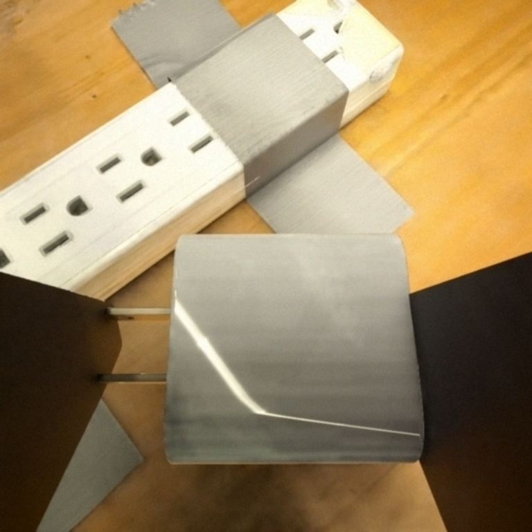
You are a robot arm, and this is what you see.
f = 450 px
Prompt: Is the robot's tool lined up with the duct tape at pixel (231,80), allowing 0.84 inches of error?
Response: No.

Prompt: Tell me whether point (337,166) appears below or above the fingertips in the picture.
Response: Above.

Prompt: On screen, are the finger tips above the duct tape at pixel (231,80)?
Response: No.

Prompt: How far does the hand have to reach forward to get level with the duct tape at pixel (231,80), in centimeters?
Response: 9.0

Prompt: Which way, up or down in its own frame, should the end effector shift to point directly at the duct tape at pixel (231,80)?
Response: up

